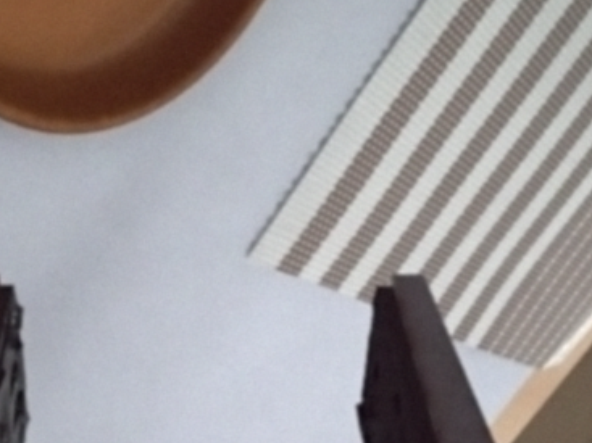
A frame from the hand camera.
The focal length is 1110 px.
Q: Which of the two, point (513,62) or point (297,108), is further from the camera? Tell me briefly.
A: Looks like point (513,62).
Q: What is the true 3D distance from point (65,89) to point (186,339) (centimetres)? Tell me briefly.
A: Best guess: 9.8 centimeters.
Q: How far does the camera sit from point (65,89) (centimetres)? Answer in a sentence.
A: The depth is 19.2 centimeters.
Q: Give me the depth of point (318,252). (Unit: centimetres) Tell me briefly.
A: 29.1 centimeters from the camera.
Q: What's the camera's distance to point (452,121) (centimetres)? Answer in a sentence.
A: Its depth is about 30.1 centimeters.
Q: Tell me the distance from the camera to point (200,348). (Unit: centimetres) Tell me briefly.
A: Around 28.1 centimeters.
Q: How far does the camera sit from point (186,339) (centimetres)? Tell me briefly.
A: Maybe 27.4 centimeters.
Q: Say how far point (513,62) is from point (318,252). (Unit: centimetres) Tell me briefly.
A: Approximately 7.3 centimeters.
